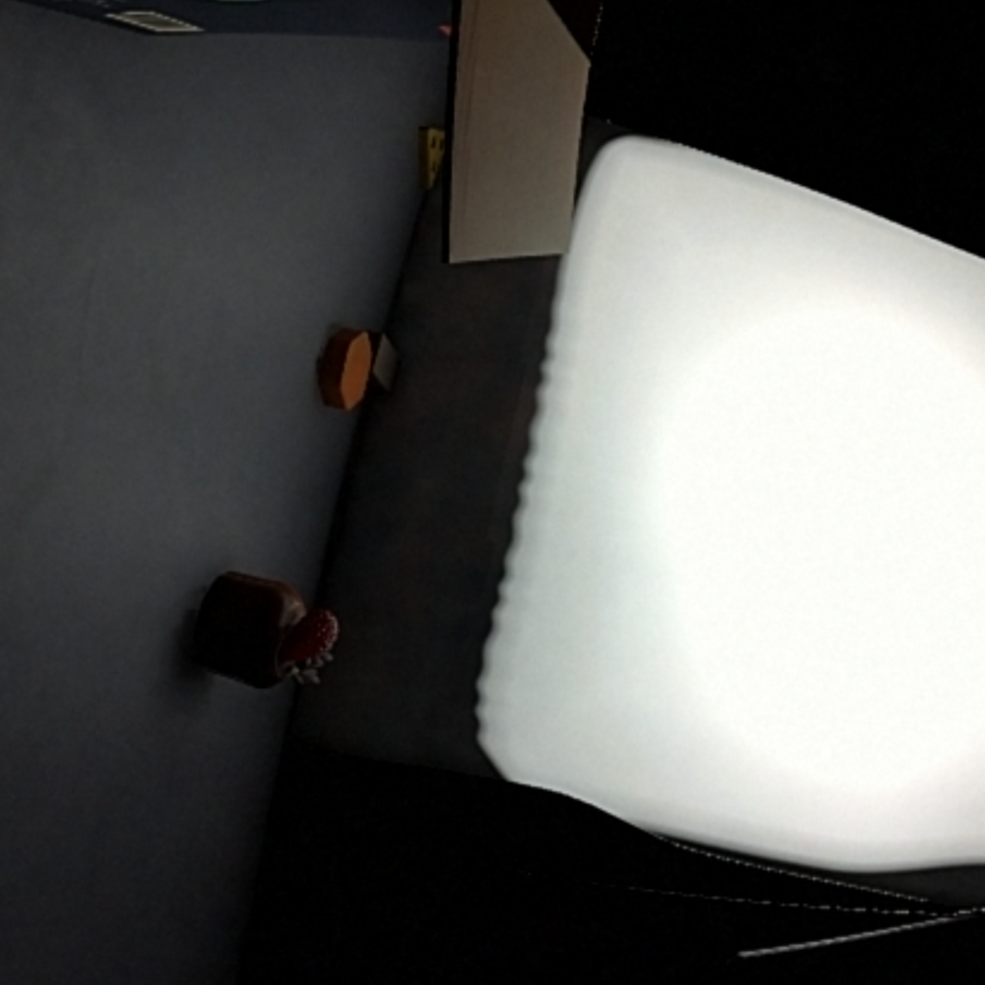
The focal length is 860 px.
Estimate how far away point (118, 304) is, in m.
0.281
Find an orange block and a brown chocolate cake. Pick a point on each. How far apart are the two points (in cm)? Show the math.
Orange block: at (355, 355), depth ≈ 50.8 cm
Brown chocolate cake: at (266, 629), depth ≈ 40.7 cm
Difference in the image plane ≈ 16.2 cm
Depth difference = 50.8 − 40.7 = 10.1 cm
Distance = √(difference in the image plane² + depth difference²) = √(16.2² + 10.1²) = 19.1 cm
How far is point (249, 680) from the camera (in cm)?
41.4
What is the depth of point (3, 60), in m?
0.181
